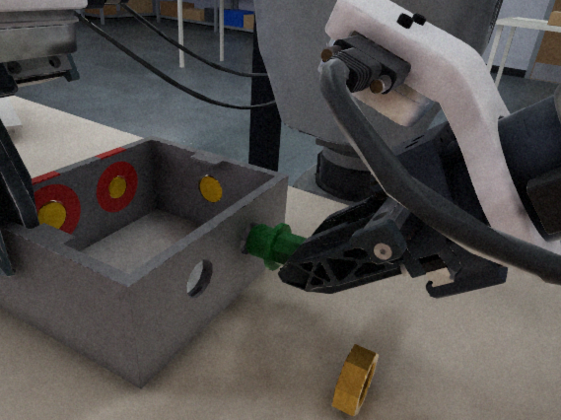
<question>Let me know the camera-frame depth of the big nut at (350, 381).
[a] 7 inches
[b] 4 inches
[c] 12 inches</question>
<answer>a</answer>
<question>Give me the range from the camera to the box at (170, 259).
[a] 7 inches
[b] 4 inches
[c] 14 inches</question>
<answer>a</answer>
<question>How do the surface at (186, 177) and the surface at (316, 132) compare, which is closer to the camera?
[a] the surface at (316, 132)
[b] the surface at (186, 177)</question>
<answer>b</answer>
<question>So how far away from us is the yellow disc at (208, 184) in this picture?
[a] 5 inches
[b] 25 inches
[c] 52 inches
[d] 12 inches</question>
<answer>d</answer>
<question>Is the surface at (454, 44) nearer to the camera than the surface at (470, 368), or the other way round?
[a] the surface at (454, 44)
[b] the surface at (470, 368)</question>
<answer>a</answer>
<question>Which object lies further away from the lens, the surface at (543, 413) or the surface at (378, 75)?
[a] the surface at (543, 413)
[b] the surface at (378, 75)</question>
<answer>a</answer>
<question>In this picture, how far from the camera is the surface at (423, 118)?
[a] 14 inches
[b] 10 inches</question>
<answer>a</answer>
